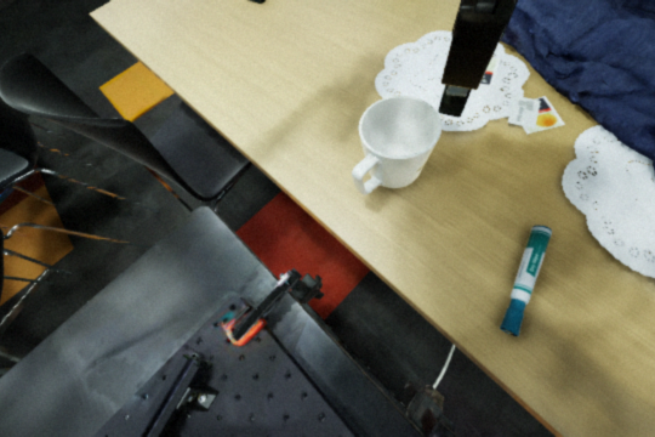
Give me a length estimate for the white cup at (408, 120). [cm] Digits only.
11.6
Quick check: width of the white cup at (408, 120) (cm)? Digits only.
8.0
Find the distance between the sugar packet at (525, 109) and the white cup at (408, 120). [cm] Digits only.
19.7
